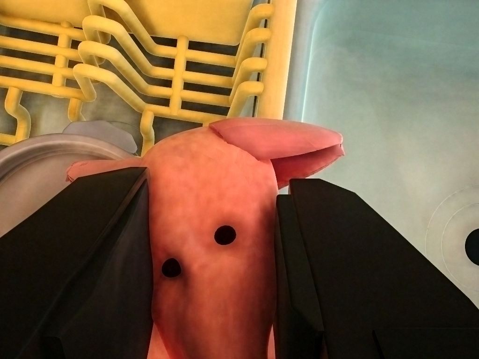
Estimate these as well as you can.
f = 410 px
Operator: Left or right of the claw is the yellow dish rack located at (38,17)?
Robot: left
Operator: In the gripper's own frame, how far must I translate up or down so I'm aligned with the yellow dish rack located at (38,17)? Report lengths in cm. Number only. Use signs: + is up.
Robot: 2.7
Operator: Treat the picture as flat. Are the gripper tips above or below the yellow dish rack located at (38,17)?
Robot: below
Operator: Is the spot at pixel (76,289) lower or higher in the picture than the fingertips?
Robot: lower
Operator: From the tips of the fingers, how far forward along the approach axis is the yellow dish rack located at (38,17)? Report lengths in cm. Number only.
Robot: 11.2
